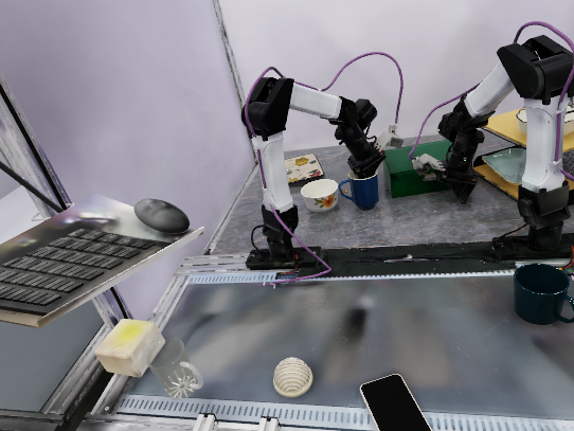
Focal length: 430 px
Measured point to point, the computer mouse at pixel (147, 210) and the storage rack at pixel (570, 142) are 98.3 centimeters apart.
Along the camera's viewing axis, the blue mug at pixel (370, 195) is 123.4 centimeters out.
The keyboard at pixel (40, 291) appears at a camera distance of 55.4 centimeters.
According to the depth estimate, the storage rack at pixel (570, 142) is 103.5 centimeters from the camera.
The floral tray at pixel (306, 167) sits 160.2 centimeters from the camera.
